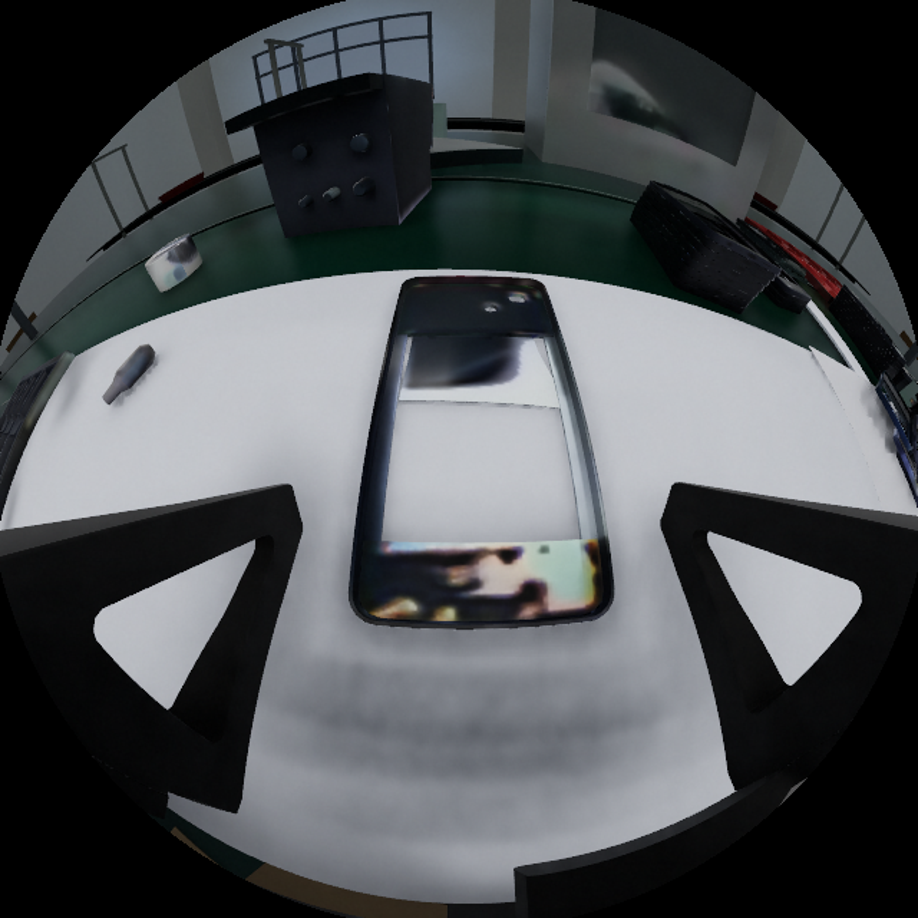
Input: How far do I shift left or right to line up with the dark box at column 324, row 174? Spell it out.
Output: Twelve centimetres left.
Input: Tell me the gap between the fingertips and the surface at column 456, row 453. Spell it out.
Output: Four centimetres.
Input: what is distance of the dark box at column 324, row 174 to the camera
Spell it out.
Output: Eighteen centimetres.
Input: Where is the surface at column 600, row 307 relative to my fingertips, in my own frame? Spell it out.
Output: Seven centimetres right, then six centimetres up, then eleven centimetres forward.
Input: left or right of the jaws: the surface at column 159, row 310
Output: Left.
Input: Vertical misalignment, gripper frame, to the dark box at column 324, row 174: how much and which way? Spell it out.
Output: Eighteen centimetres up.
